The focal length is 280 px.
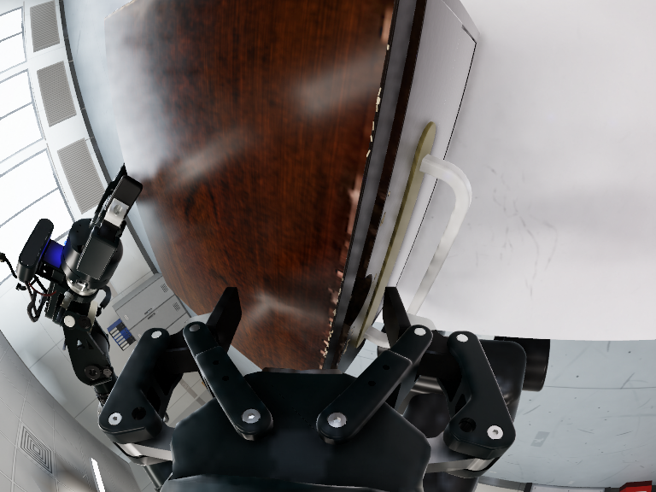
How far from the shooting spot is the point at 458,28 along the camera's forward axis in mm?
103

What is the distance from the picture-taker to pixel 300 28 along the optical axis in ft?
0.240

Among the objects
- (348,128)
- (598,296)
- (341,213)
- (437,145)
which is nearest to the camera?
(348,128)

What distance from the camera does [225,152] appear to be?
0.126 meters

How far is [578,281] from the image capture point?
0.229 m

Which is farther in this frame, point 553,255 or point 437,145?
point 553,255

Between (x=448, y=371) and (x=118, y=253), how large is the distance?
0.338 m

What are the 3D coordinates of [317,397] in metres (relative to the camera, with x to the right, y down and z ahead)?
(-0.004, 0.051, 0.086)

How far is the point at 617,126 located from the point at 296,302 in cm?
30.7

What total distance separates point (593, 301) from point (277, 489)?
1.219 feet

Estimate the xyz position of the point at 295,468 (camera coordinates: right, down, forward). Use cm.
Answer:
(-0.9, 6.2, 6.1)

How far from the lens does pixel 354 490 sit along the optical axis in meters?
0.040

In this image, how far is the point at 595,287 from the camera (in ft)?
0.711

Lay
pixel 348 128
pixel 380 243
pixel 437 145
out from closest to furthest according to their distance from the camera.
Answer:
pixel 348 128, pixel 380 243, pixel 437 145

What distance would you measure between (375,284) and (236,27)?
161 mm

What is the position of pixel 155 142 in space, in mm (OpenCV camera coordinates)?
(-123, -73, 166)

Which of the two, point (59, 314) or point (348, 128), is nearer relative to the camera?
point (348, 128)

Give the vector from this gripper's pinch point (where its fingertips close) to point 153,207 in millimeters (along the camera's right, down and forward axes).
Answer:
(-154, -62, 59)

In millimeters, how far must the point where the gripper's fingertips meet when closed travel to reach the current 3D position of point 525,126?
235

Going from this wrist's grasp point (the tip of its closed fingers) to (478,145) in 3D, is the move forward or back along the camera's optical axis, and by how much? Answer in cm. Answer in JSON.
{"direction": "forward", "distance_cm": 6.6}

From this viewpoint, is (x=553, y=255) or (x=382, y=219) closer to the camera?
(x=382, y=219)

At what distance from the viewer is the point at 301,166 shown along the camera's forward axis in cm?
10.5

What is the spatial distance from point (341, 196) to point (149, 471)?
0.540m

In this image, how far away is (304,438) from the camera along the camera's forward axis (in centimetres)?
7.1

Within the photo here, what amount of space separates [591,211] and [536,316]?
0.502 ft

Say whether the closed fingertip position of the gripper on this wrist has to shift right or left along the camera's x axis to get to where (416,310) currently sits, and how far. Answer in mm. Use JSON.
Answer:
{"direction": "right", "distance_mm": 71}

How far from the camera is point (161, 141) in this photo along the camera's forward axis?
16.0cm
